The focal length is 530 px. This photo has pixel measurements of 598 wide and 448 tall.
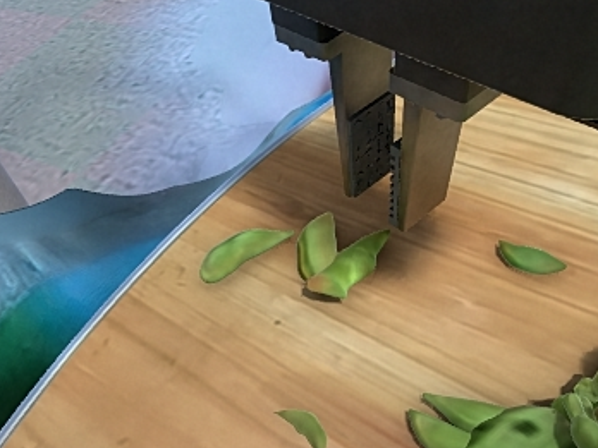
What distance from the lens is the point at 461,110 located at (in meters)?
0.146

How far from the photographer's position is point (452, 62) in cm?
13.5

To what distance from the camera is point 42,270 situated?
0.273 meters

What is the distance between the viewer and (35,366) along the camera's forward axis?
271mm

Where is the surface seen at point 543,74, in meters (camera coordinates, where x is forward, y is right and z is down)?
(0.120, 0.048, -0.029)

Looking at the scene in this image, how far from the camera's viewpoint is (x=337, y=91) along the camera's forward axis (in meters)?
0.192

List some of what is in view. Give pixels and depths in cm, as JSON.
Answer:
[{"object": "pod shell", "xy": [329, 284], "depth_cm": 20.6}]

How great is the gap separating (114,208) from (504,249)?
0.230 meters

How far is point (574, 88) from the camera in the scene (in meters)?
0.117

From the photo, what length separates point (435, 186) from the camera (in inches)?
8.07

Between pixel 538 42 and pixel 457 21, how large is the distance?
0.019 m

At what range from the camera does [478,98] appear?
14.7 centimetres

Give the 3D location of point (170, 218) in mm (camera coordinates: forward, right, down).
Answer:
(371, -94, -2)
